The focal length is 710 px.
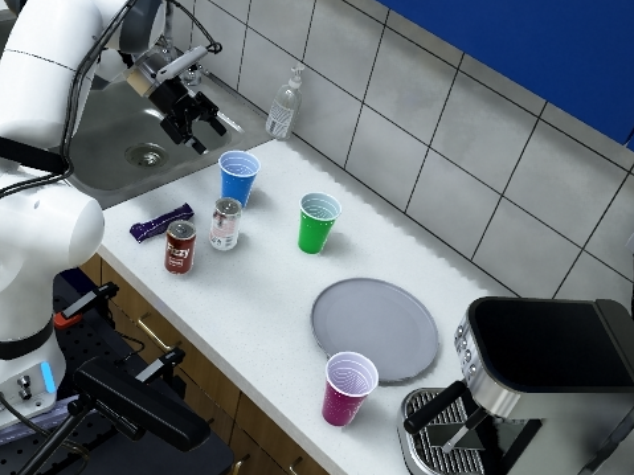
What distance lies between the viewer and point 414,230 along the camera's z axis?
169.3cm

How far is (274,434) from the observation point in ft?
4.469

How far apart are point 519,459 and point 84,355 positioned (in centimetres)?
75.1

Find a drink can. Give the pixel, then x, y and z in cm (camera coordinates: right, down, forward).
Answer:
[176,237], at (-26.4, 0.0, 136.6)

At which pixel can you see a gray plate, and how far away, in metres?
[383,311], 1.470 metres

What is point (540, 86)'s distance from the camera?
3.158 feet

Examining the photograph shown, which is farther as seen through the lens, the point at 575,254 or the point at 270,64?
the point at 270,64

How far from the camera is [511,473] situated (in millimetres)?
1168

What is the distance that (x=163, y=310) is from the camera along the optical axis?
1397 mm

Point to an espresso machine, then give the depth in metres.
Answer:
(592,361), 1.076 metres

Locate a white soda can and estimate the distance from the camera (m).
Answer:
(221, 212), 1.443 m

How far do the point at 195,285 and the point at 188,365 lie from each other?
18.2cm

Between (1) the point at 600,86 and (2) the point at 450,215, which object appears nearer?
(1) the point at 600,86

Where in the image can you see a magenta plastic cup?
(347, 398)

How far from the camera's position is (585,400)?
104.1 cm

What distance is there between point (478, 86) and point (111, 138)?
0.979 metres

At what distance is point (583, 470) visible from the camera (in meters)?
1.200

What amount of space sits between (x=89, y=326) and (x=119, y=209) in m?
0.326

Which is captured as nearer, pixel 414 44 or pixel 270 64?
pixel 414 44

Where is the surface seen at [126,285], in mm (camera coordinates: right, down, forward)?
(-402, 100, 1536)

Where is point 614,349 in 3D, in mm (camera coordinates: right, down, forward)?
(469, 177, 1105)

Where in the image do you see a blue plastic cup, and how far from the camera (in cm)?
(242, 163), 160.5 cm

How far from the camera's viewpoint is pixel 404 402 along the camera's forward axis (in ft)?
4.145
